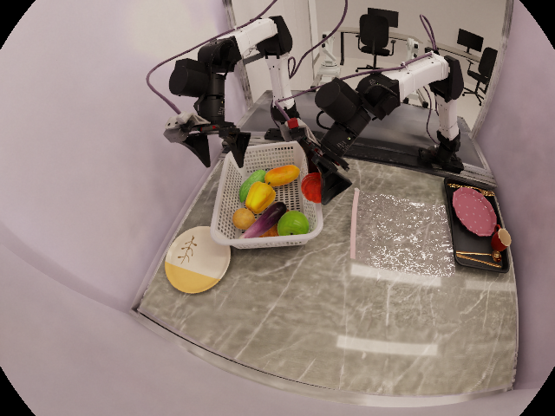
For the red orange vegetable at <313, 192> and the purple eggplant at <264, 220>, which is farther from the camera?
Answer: purple eggplant
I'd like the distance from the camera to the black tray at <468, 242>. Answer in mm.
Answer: 482
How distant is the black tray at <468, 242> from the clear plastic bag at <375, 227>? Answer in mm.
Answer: 320
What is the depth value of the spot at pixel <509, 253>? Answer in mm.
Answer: 421
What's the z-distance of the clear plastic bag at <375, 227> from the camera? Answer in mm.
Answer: 566
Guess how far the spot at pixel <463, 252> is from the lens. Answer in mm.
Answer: 464
